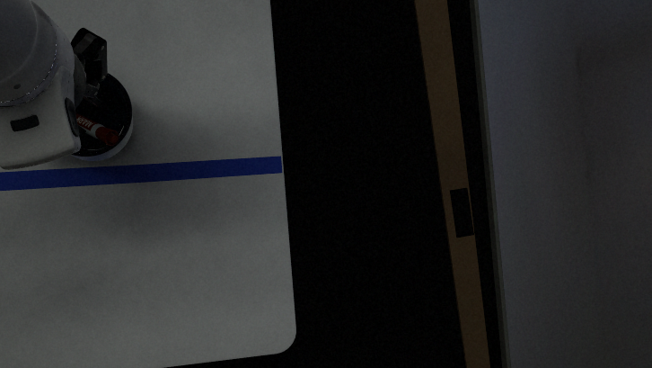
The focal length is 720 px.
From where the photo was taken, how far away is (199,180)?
3.030 feet

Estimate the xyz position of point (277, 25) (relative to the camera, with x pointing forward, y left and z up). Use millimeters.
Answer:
(1715, 114, 375)

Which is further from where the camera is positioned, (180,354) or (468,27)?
(468,27)

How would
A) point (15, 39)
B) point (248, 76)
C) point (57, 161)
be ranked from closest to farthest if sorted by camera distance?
point (15, 39) → point (57, 161) → point (248, 76)

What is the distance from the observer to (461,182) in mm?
1786

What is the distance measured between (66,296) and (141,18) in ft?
1.175

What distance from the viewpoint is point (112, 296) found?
0.892m

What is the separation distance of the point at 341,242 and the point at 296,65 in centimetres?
43.5

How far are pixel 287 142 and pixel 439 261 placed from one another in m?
0.473

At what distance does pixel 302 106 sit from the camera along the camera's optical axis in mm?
1717

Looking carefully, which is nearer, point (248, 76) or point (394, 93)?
point (248, 76)

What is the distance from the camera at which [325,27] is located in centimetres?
174.1

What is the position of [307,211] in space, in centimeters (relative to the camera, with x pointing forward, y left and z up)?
(170.6, 4.3, -6.6)

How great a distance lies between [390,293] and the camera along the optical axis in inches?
68.50

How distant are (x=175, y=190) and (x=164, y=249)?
0.249 feet

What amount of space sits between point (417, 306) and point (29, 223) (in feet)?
3.548

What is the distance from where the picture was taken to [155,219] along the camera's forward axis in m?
0.909

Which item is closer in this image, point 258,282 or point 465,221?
point 258,282

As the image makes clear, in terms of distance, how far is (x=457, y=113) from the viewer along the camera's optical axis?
1.793 metres

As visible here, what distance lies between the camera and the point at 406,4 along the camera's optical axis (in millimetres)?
1790

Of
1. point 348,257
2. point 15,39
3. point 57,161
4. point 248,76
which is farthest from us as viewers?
point 348,257

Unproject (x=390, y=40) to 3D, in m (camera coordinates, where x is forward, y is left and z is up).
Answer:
(1.776, -0.158, 0.354)

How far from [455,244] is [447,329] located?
21.0 cm
